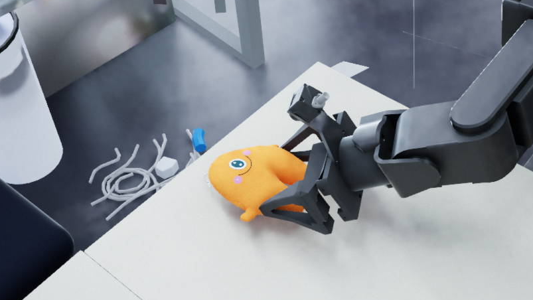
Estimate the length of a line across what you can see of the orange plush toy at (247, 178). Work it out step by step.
Actual size ≈ 8.4 cm
Opposite edges: (225, 198), (282, 149)
Size in the image = √((282 - 225)² + (198 - 149)²) = 75 px
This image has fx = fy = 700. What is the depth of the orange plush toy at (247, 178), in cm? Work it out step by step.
Depth = focal length · actual size / size in the image = 700 · 8.4 / 75 = 78.4 cm
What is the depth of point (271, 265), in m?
0.75
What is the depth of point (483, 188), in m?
0.81
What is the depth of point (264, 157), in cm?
76.1
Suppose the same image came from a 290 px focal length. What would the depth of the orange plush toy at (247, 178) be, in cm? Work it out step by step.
Depth = focal length · actual size / size in the image = 290 · 8.4 / 75 = 32.5 cm
